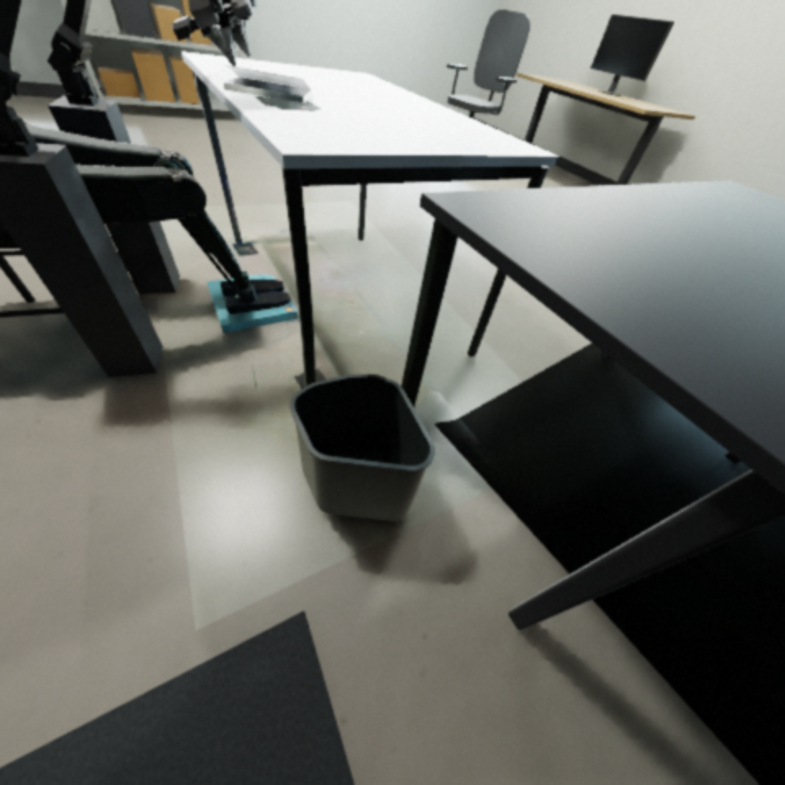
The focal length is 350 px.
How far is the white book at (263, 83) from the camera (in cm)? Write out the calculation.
Real size ≈ 22.9 cm
Edges: (232, 78), (312, 92)
Apparent size = √((312 - 232)² + (92 - 78)²) = 81 px
Distance = focal length · real size / apparent size = 350 · 22.9 / 81 = 99.0 cm
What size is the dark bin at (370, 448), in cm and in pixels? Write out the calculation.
Real size ≈ 40.1 cm
Edges: (351, 374), (381, 519)
Apparent size = √((381 - 351)² + (519 - 374)²) = 148 px
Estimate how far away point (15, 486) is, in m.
0.887
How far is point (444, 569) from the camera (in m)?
0.896
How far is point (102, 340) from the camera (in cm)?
105.7
